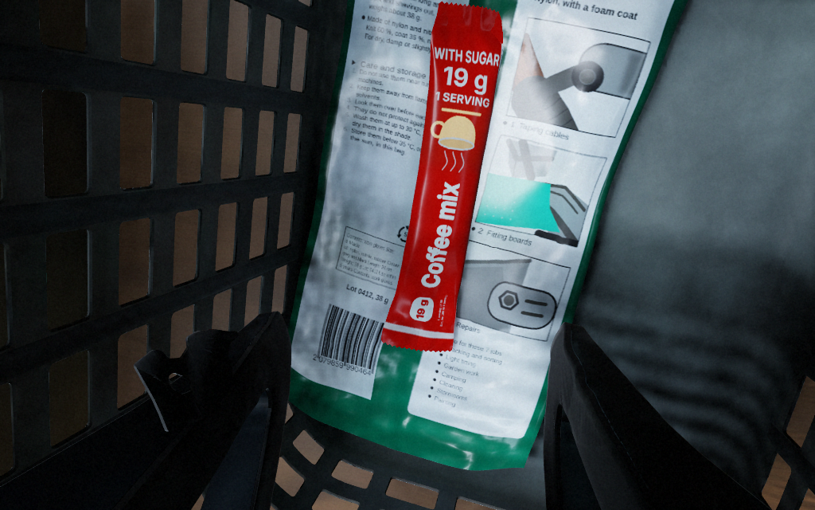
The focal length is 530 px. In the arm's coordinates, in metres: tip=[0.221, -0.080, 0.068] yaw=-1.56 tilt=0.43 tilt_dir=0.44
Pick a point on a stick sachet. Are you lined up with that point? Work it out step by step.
Stick sachet: pixel (458, 170)
Where the gripper would land: (484, 225)
Gap right in the picture ≈ -0.014 m
Gap up in the picture ≈ 0.025 m
Picture right, in the arm's axes = (cos(yaw), sin(yaw)) = (cos(-1.56), sin(-1.56)) = (0.011, -1.000)
Picture up, in the arm's axes = (-sin(yaw), cos(yaw)) = (1.000, 0.011)
Move = gap right × picture right + gap up × picture up = -0.014 × (0.011, -1.000) + 0.025 × (1.000, 0.011) = (0.025, 0.014) m
Goal = tip + move = (0.221, -0.080) + (0.025, 0.014) = (0.246, -0.066) m
Length of the move = √(0.025² + 0.014²) = 0.029 m
Lined up (within 0.02 m)? 0.029 ≥ 0.02, so no
